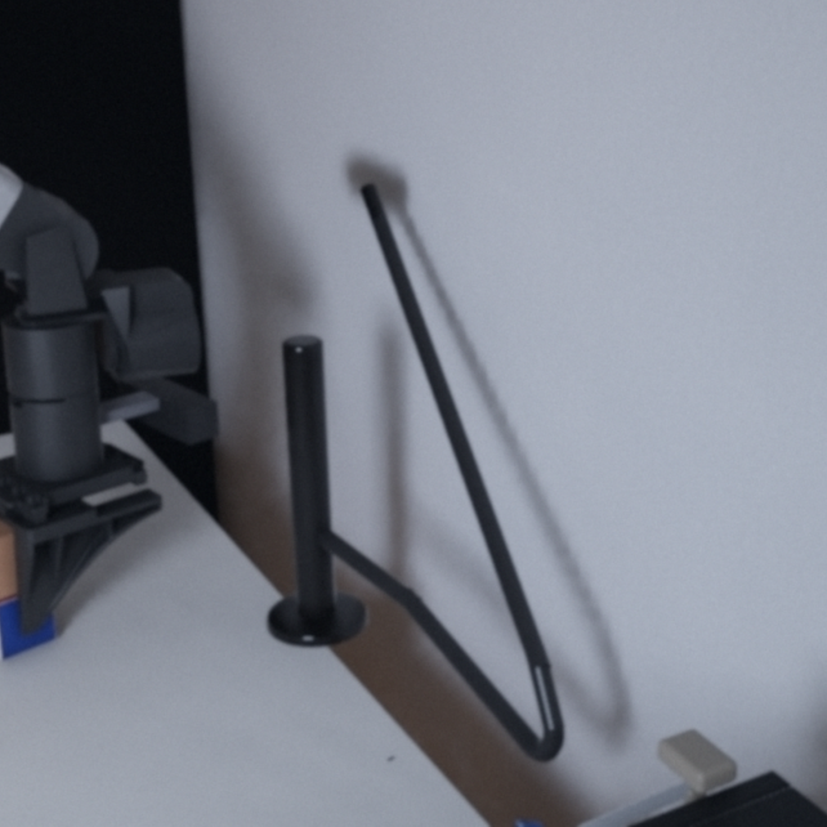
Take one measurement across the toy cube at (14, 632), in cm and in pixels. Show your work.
Actual size ~ 4.3 cm
Edge pixels: (14, 594), (14, 656)
Apparent size = 656 - 594 = 62 px
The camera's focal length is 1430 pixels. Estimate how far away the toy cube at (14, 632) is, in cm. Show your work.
Distance = focal length * actual size / apparent size = 1430 * 4.3 / 62 = 99.2 cm
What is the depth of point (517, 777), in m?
1.005
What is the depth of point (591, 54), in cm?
77.8
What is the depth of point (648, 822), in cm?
54.8
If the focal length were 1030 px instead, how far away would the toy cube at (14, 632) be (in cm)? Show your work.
Distance = focal length * actual size / apparent size = 1030 * 4.3 / 62 = 71.4 cm
